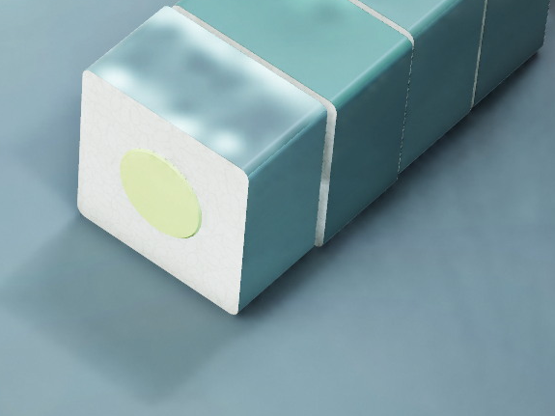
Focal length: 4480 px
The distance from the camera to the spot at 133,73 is 0.758 m.
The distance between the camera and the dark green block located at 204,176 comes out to 0.754 m.
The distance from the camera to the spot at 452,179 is 0.797 m.
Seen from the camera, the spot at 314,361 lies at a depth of 0.766 m.
